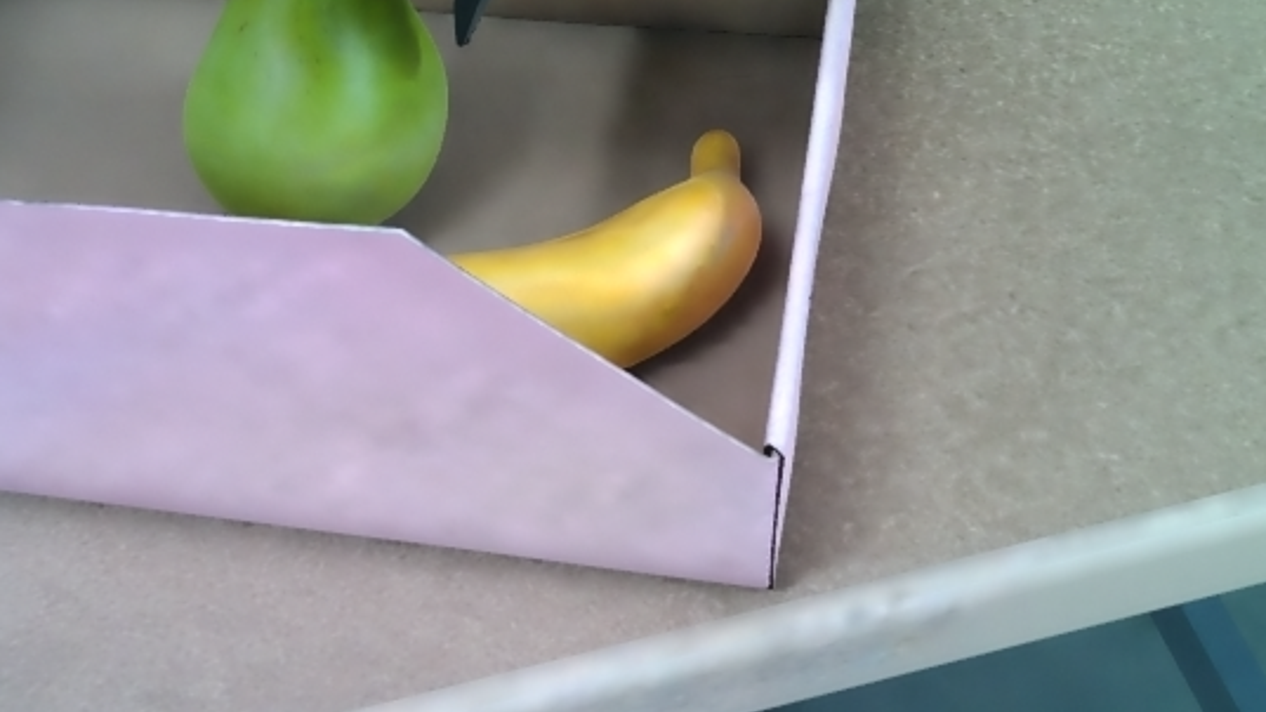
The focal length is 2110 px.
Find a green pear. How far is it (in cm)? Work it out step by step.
Location: (312, 10)
Opposite edges: (221, 14), (447, 114)
Size in pixels = √((447 - 221)² + (114 - 14)²) = 247 px
Actual size ≈ 6.8 cm
Distance = focal length × actual size / size in pixels = 2110 × 6.8 / 247 = 58.1 cm
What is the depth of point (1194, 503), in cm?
51.3
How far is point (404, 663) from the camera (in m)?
0.501
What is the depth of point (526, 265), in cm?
53.0
